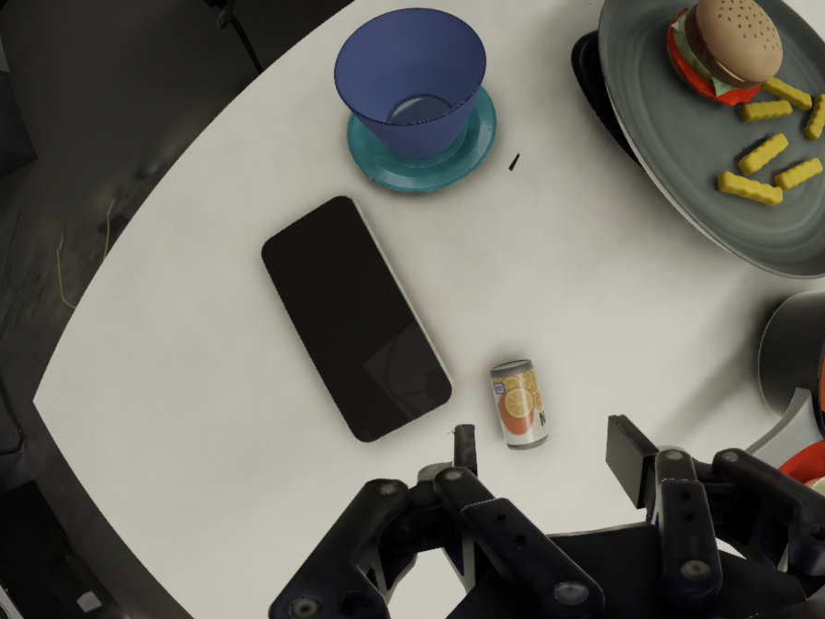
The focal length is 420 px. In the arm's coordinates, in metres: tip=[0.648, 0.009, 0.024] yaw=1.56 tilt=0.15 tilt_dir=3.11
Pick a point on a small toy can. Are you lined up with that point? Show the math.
Small toy can: pixel (518, 377)
Where the gripper would land: (515, 403)
Offset right in the image ≈ 0.002 m
Offset up in the image ≈ 0.015 m
Image right, in the arm's axes = (cos(yaw), sin(yaw)) = (cos(1.56), sin(1.56)) = (0.011, 1.000)
Image up, in the arm's axes = (-sin(yaw), cos(yaw)) = (-1.000, 0.011)
Move = offset right × image right + offset up × image up = 0.002 × (0.011, 1.000) + 0.015 × (-1.000, 0.011) = (-0.015, 0.002) m
Target = tip + move = (0.648, 0.009) + (-0.015, 0.002) = (0.633, 0.011) m
Distance to move = √((-0.015)² + 0.002²) = 0.015 m
Lined up (within 0.02 m)? 0.015 < 0.02, so yes
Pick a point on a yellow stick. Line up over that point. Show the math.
Yellow stick: pixel (749, 109)
Where the gripper would land: (515, 403)
Offset right in the image ≈ 0.175 m
Offset up in the image ≈ 0.190 m
Image right, in the arm's axes = (cos(yaw), sin(yaw)) = (cos(1.56), sin(1.56)) = (0.011, 1.000)
Image up, in the arm's axes = (-sin(yaw), cos(yaw)) = (-1.000, 0.011)
Move = offset right × image right + offset up × image up = 0.175 × (0.011, 1.000) + 0.190 × (-1.000, 0.011) = (-0.188, 0.177) m
Target = tip + move = (0.648, 0.009) + (-0.188, 0.177) = (0.460, 0.186) m
Distance to move = √((-0.188)² + 0.177²) = 0.258 m
Lined up already (within 0.02 m)? 0.258 ≥ 0.02, so no
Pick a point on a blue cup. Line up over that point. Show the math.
Blue cup: pixel (396, 87)
Where the gripper would land: (515, 403)
Offset right in the image ≈ -0.064 m
Offset up in the image ≈ 0.206 m
Image right, in the arm's axes = (cos(yaw), sin(yaw)) = (cos(1.56), sin(1.56)) = (0.011, 1.000)
Image up, in the arm's axes = (-sin(yaw), cos(yaw)) = (-1.000, 0.011)
Move = offset right × image right + offset up × image up = -0.064 × (0.011, 1.000) + 0.206 × (-1.000, 0.011) = (-0.207, -0.062) m
Target = tip + move = (0.648, 0.009) + (-0.207, -0.062) = (0.441, -0.053) m
Distance to move = √((-0.207)² + (-0.062)²) = 0.216 m
Lined up already (within 0.02 m)? 0.216 ≥ 0.02, so no
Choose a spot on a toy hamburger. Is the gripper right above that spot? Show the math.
Toy hamburger: pixel (710, 53)
Where the gripper would land: (515, 403)
Offset right in the image ≈ 0.127 m
Offset up in the image ≈ 0.206 m
Image right, in the arm's axes = (cos(yaw), sin(yaw)) = (cos(1.56), sin(1.56)) = (0.011, 1.000)
Image up, in the arm's axes = (-sin(yaw), cos(yaw)) = (-1.000, 0.011)
Move = offset right × image right + offset up × image up = 0.127 × (0.011, 1.000) + 0.206 × (-1.000, 0.011) = (-0.205, 0.129) m
Target = tip + move = (0.648, 0.009) + (-0.205, 0.129) = (0.443, 0.138) m
Distance to move = √((-0.205)² + 0.129²) = 0.242 m
Lined up (within 0.02 m)? 0.242 ≥ 0.02, so no
